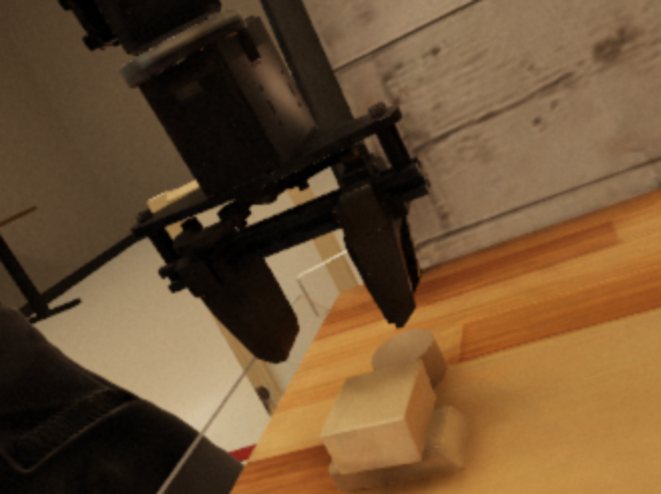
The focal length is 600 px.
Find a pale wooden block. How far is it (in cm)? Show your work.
Pixel: (354, 426)
Edges: (319, 434), (433, 407)
Size in the image = √((433 − 319)² + (434 − 407)²) = 117 px
True size ≈ 3.8 cm
Depth = focal length × true size ÷ size in the image = 600 × 3.8 ÷ 117 = 19.5 cm
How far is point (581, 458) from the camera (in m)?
0.164
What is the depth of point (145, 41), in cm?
16.5
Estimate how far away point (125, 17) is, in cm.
16.3
